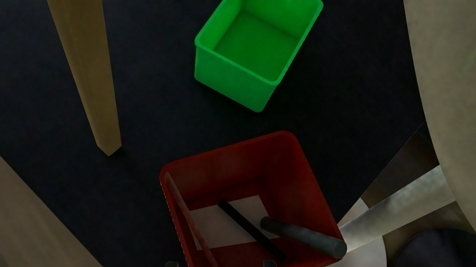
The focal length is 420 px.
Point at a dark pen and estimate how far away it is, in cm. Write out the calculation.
Pixel: (251, 228)
Edges: (219, 201), (285, 260)
Span in the image = √((285 - 219)² + (260 - 201)²) = 89 px
Physical span ≈ 9.2 cm
Depth = focal length × physical span / span in the image = 420 × 9.2 / 89 = 43.4 cm
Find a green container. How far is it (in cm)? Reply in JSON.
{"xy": [271, 36], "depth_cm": 55.8}
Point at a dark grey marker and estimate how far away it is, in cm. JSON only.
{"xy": [340, 245], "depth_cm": 35.5}
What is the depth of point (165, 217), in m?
0.449
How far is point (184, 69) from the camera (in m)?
0.523
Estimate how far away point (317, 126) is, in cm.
51.9
